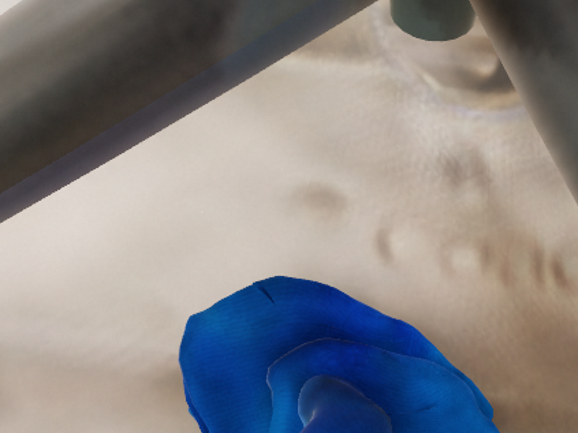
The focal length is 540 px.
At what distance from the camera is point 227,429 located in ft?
0.620

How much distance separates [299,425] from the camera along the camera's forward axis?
0.189m

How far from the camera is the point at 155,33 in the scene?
178 millimetres

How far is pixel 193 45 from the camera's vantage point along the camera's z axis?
18.3cm

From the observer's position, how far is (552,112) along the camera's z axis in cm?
16.2

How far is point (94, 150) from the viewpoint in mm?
190

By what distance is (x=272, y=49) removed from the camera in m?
0.200

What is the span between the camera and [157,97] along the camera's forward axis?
18.8 cm
